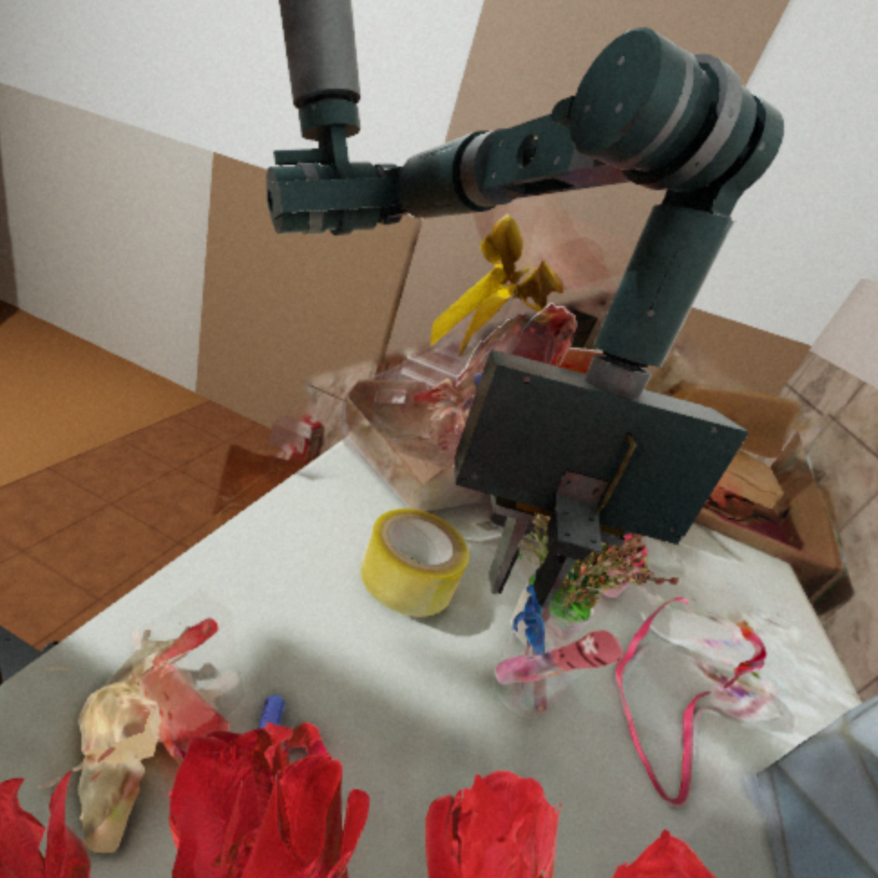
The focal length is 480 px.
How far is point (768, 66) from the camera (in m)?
1.268
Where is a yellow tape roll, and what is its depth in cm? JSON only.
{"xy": [437, 569], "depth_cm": 52.9}
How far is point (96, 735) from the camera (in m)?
0.342
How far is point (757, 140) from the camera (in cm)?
22.2
